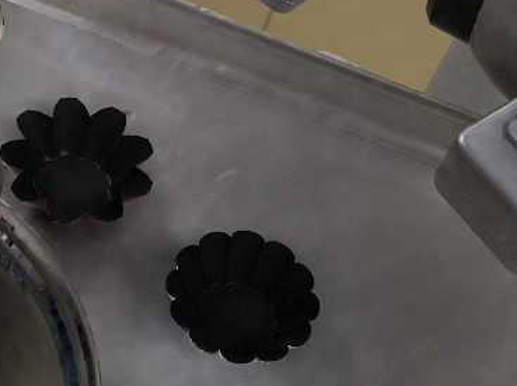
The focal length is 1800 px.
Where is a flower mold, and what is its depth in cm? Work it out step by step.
Pixel: (83, 169)
Edges: (77, 99), (77, 219)
Size in the image = 219 - 99 = 120 px
Real size ≈ 5.4 cm
Distance = focal length × real size / size in the image = 1800 × 5.4 / 120 = 81.0 cm
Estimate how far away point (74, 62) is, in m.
0.834
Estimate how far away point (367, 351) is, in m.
0.761
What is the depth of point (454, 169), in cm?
50.5
